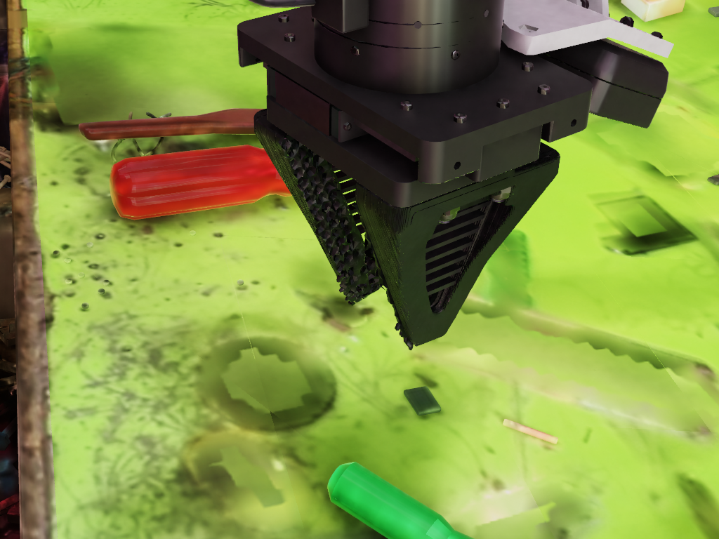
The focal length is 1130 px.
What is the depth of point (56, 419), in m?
0.47
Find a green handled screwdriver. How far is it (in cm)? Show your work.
Position in the image: (388, 508)
Opposite edges: (384, 536), (409, 496)
Span in the image = √((409 − 384)² + (536 − 496)²) = 47 px
Actual span ≈ 1.8 cm
Distance from the camera = focal length × actual span / span in the image = 1130 × 1.8 / 47 = 43.3 cm
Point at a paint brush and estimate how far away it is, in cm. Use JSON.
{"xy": [127, 130], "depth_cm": 62.3}
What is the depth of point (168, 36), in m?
0.76
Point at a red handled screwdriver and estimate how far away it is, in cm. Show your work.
Position in the image: (206, 187)
Opposite edges: (194, 150), (203, 210)
Span in the image = √((203 − 194)² + (210 − 150)²) = 61 px
Actual span ≈ 3.2 cm
Distance from the camera = focal length × actual span / span in the image = 1130 × 3.2 / 61 = 59.3 cm
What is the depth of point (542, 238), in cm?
61.2
